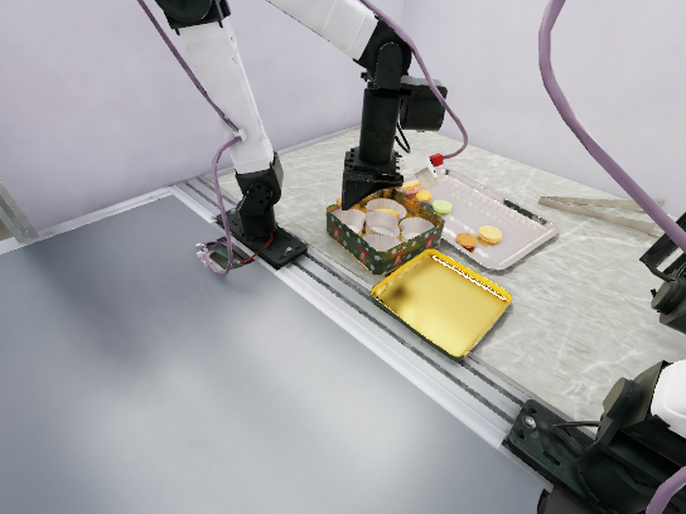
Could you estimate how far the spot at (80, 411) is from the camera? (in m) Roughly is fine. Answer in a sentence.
From the viewpoint of this photo, the spot at (80, 411) is 0.42 metres away.
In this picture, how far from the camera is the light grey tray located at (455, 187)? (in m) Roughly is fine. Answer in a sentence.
The light grey tray located at (455, 187) appears at a camera distance of 0.85 metres.
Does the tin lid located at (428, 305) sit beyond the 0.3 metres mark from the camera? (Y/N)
Y
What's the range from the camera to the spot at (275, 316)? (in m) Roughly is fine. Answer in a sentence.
The spot at (275, 316) appears at a camera distance of 0.52 metres.
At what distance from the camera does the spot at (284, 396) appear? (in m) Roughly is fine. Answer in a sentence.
The range from the camera to the spot at (284, 396) is 0.43 metres.
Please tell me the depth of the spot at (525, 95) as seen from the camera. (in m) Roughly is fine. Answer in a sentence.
Along the camera's viewing axis, the spot at (525, 95) is 0.89 metres out.
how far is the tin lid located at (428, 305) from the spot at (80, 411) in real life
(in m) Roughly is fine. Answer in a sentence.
As the crow flies, the spot at (80, 411) to the tin lid located at (428, 305) is 0.47 metres.
